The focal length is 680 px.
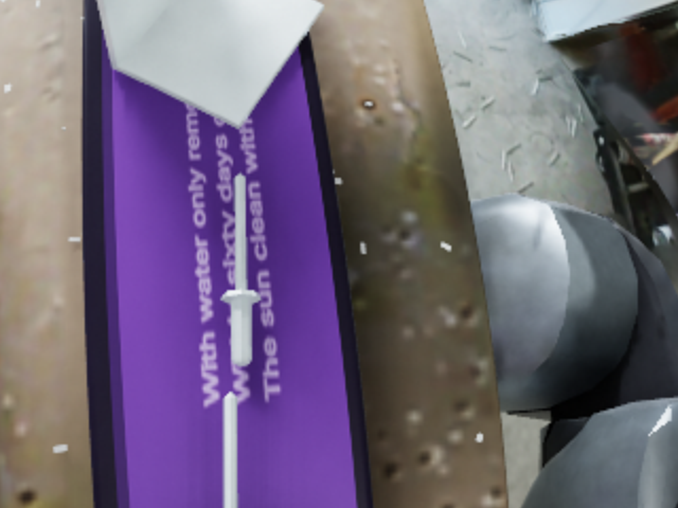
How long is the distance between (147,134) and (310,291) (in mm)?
50

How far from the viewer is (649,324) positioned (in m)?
0.257

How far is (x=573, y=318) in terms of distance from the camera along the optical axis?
25.0 centimetres

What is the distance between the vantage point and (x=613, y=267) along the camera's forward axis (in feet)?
0.856

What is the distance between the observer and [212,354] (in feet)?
0.429

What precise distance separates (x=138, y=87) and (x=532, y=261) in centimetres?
17.2

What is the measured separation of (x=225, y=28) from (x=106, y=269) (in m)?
0.065

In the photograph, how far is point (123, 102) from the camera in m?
0.146

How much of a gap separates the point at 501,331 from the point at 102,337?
6.95 inches

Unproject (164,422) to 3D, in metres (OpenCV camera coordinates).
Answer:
(-0.033, 0.032, 0.125)

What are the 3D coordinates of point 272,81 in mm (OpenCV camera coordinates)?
(-14, -40, 154)

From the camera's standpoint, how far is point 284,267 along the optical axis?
0.458 ft

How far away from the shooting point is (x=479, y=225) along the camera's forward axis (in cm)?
28.4

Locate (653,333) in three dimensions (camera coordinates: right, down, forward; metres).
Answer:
(0.127, 0.027, 0.255)

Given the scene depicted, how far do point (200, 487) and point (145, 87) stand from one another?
0.089m

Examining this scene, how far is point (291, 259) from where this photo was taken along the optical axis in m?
0.140

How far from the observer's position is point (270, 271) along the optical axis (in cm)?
13.9
